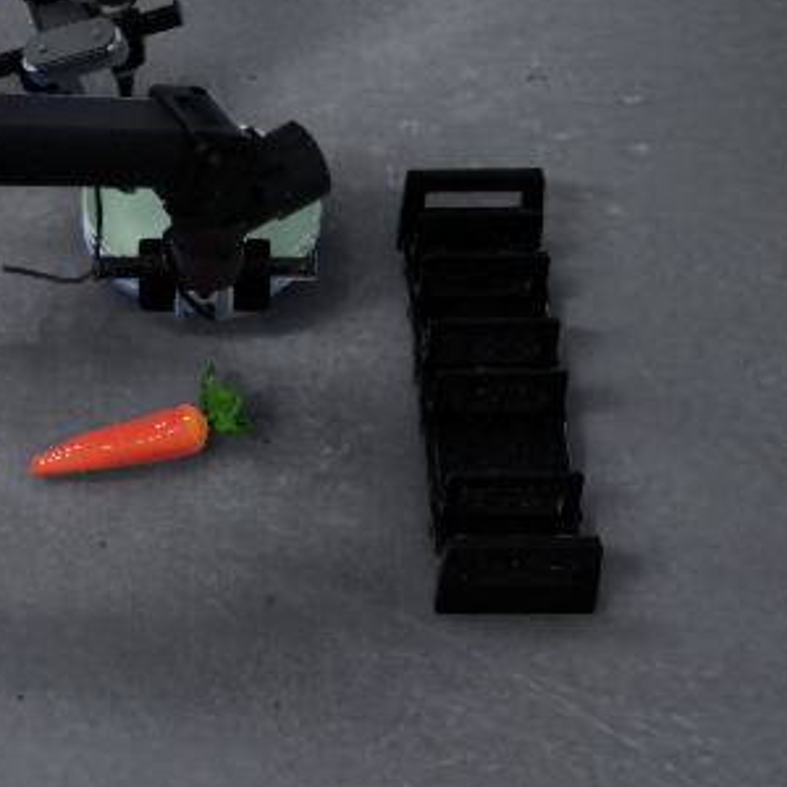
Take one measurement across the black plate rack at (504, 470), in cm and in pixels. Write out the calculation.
True span ≈ 11.9 cm
Edges: (417, 400), (566, 385)
Apparent span = √((566 − 417)² + (400 − 385)²) = 150 px
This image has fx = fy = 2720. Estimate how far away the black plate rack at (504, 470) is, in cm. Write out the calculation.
Distance from the camera = focal length × true span / apparent span = 2720 × 11.9 / 150 = 215.8 cm
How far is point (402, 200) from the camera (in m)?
2.262
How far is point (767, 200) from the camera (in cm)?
232.0
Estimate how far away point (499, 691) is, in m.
1.994
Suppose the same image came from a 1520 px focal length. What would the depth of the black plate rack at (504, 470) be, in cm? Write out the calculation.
Distance from the camera = focal length × true span / apparent span = 1520 × 11.9 / 150 = 120.6 cm
